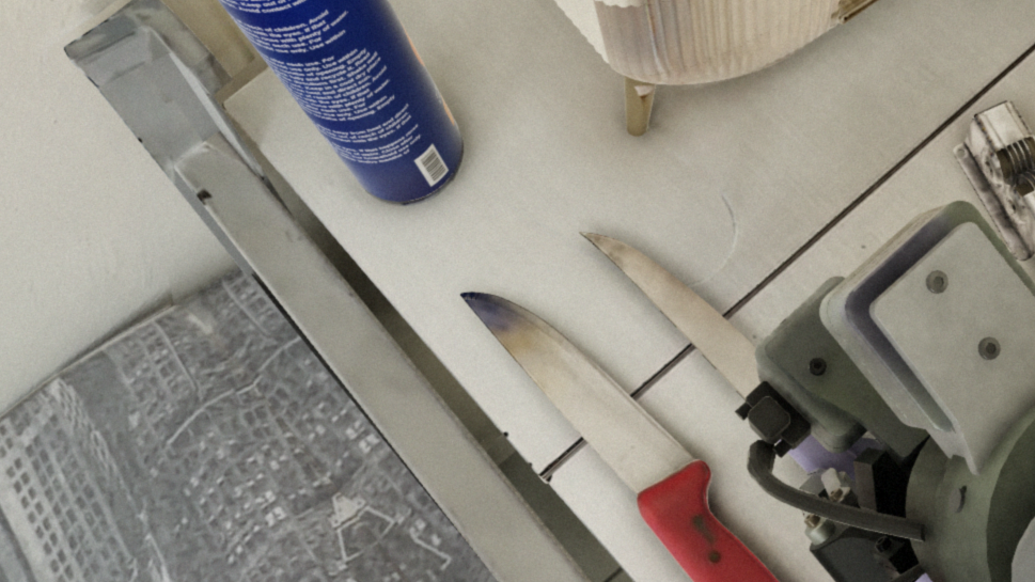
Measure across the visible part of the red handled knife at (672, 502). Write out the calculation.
Actual size ≈ 3.7 cm
Edge pixels: (646, 524), (711, 471)
Size in the image = √((711 − 646)² + (524 − 471)²) = 84 px
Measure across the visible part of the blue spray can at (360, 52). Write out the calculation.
Actual size ≈ 5.6 cm
Edge pixels: (297, 101), (401, 21)
Size in the image = √((401 − 297)² + (101 − 21)²) = 131 px
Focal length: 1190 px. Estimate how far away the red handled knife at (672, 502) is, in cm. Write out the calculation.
Depth = focal length × actual size ÷ size in the image = 1190 × 3.7 ÷ 84 = 52.4 cm
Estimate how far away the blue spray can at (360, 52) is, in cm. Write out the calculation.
Depth = focal length × actual size ÷ size in the image = 1190 × 5.6 ÷ 131 = 50.9 cm
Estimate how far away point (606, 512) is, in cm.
54.1
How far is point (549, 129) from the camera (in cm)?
60.3
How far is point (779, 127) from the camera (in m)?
0.59
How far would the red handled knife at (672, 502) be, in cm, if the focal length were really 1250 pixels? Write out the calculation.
Depth = focal length × actual size ÷ size in the image = 1250 × 3.7 ÷ 84 = 55.1 cm
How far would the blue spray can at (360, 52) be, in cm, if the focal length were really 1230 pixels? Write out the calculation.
Depth = focal length × actual size ÷ size in the image = 1230 × 5.6 ÷ 131 = 52.6 cm
